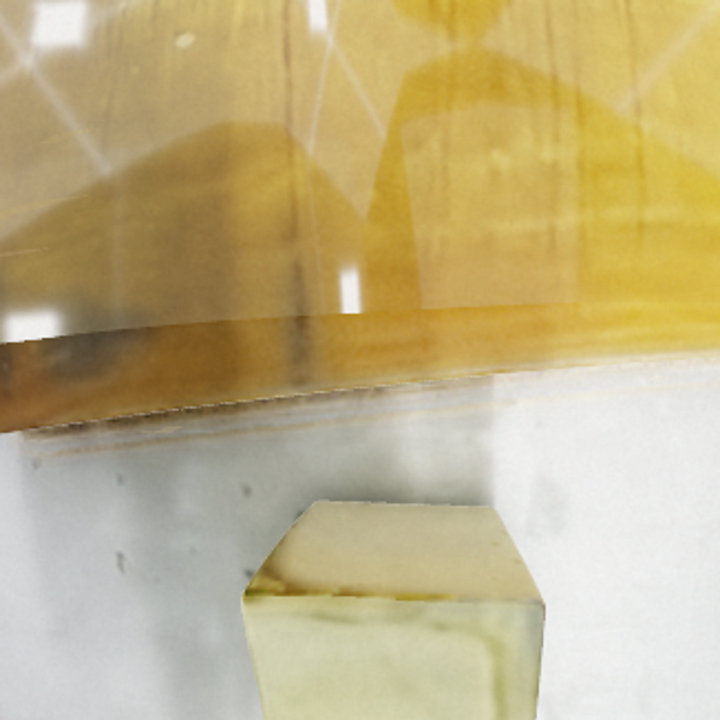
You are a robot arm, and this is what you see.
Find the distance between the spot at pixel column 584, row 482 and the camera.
6.5 inches
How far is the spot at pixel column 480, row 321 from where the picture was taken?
5.4 inches
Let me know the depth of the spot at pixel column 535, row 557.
6.6 inches
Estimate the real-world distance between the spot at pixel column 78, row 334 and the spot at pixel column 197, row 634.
4.0 inches
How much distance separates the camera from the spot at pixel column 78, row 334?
5.6 inches
